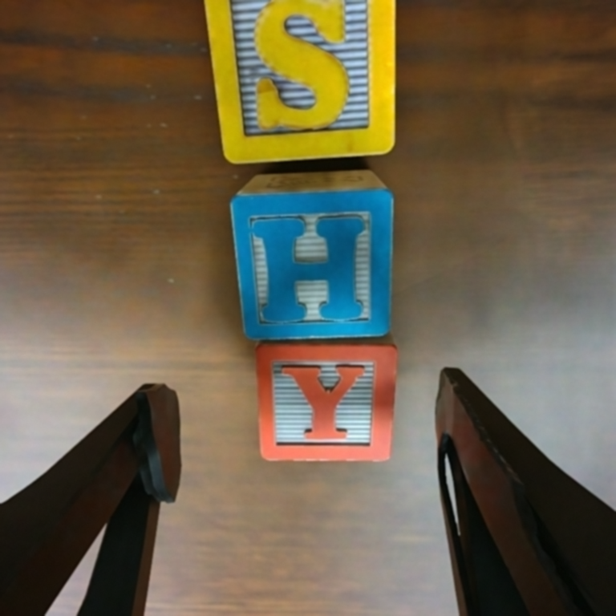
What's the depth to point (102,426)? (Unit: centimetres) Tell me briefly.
Somewhere near 8 cm.
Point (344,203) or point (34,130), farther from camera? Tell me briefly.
Farther: point (34,130)
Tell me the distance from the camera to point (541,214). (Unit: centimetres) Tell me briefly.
Depth: 12 cm.
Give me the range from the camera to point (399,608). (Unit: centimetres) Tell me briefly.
About 17 cm from the camera.
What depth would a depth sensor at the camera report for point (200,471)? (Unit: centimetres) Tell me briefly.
Maybe 15 cm.
